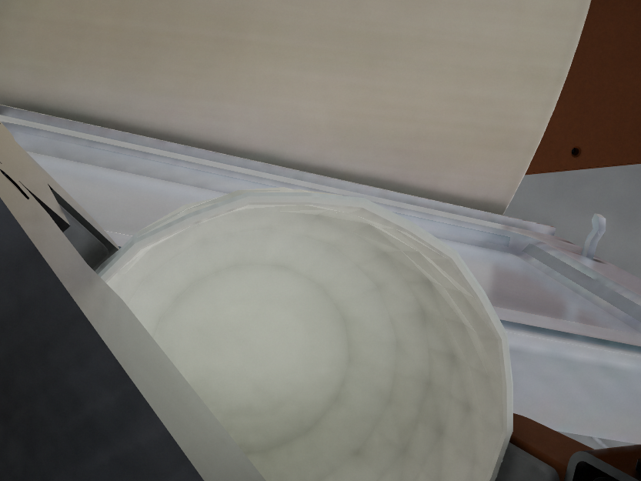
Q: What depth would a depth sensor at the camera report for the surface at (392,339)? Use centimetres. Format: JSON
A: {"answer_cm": 22.0}
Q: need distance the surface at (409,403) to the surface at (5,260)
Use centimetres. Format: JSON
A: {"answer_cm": 15.4}
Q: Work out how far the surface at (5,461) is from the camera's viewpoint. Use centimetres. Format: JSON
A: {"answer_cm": 6.8}
